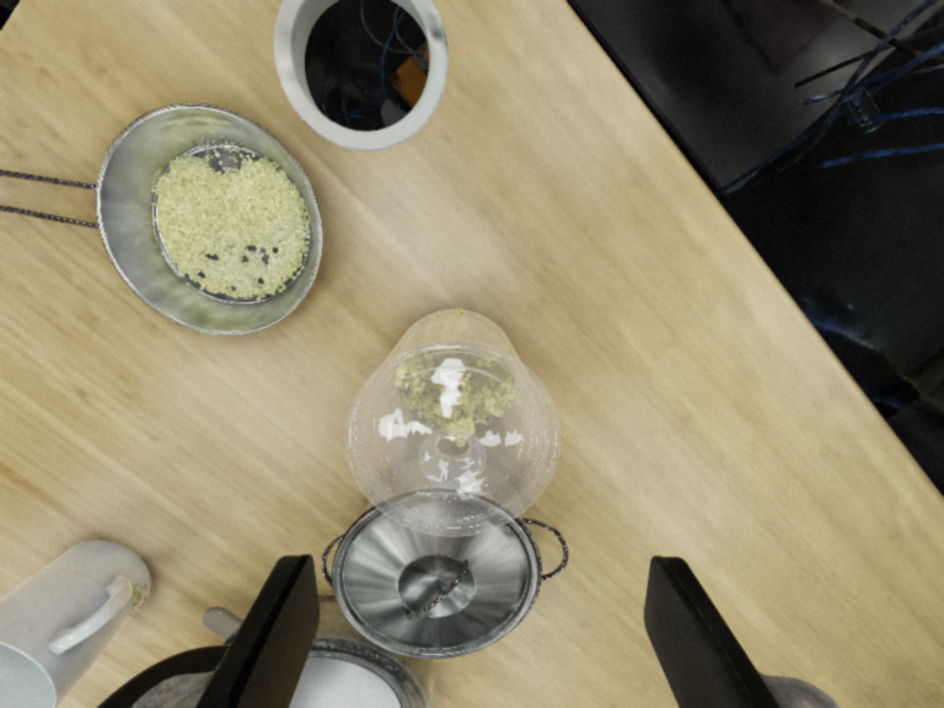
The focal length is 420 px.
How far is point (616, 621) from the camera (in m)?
0.338
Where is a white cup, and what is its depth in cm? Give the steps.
Location: (57, 615)
Edge pixels: (15, 587), (99, 656)
Size in pixels = √((99 − 15)² + (656 − 587)²) = 109 px
True size ≈ 6.7 cm
Distance from the camera = focal length × true size / size in pixels = 420 × 6.7 / 109 = 25.8 cm
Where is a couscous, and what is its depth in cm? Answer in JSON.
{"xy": [189, 218], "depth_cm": 24.6}
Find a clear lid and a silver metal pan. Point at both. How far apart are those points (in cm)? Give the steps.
Clear lid: at (424, 462), depth ≈ 16.3 cm
Silver metal pan: at (123, 240), depth ≈ 23.6 cm
Offset across the image ≈ 20.7 cm
Depth offset = 23.6 − 16.3 = 7.3 cm
Total distance = √(offset across the image² + depth offset²) = √(20.7² + 7.3²) = 21.9 cm
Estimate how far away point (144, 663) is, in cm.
34.0
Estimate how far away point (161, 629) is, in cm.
33.2
